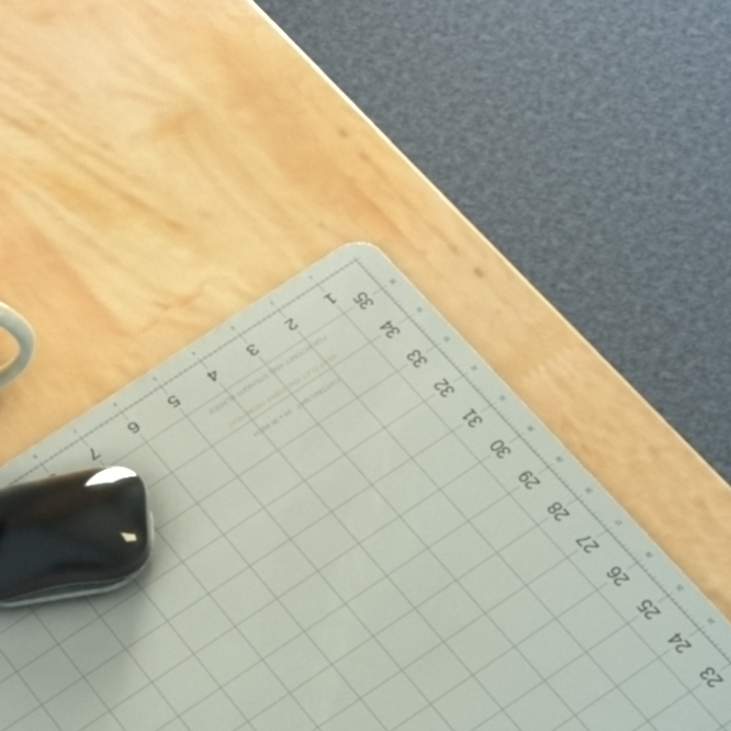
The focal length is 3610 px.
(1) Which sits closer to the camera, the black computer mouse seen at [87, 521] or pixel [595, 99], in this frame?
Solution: The black computer mouse seen at [87, 521].
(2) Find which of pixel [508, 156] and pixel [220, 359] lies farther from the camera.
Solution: Pixel [508, 156].
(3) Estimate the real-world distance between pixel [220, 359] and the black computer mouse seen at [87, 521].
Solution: 0.5 ft.
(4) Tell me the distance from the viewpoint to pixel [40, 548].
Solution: 6.0 ft.
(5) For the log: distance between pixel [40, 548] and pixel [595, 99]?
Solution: 4.0 ft.
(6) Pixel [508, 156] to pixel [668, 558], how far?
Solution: 3.8 ft.
